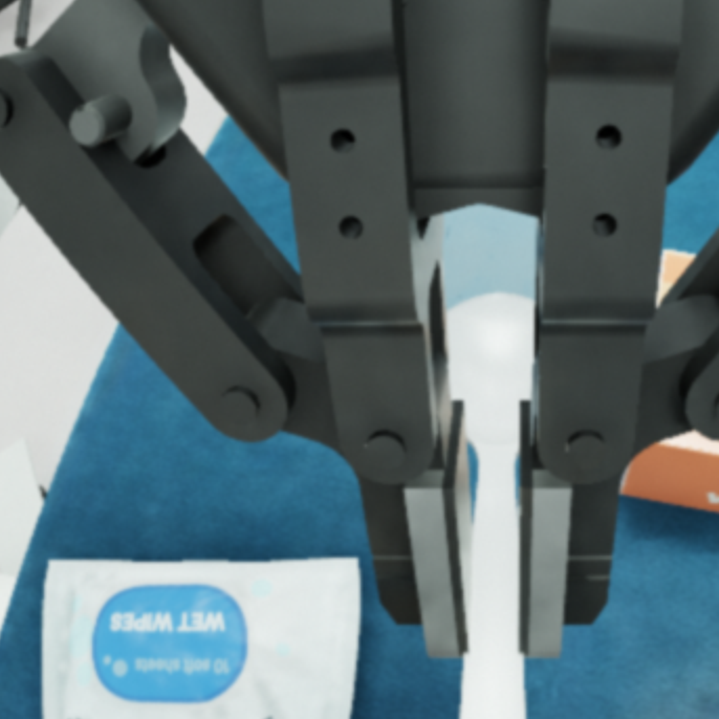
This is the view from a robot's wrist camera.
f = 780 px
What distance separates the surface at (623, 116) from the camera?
6.8 cm.

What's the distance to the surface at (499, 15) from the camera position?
7.1 cm from the camera.

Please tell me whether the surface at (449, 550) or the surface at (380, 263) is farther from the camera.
The surface at (449, 550), by depth.

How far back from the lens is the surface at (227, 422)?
Maybe 9.9 cm.

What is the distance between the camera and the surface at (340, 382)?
It's roughly 9.3 cm from the lens.

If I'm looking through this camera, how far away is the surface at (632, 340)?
Maybe 8.4 cm.

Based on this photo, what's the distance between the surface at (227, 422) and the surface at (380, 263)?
My estimate is 3.3 cm.

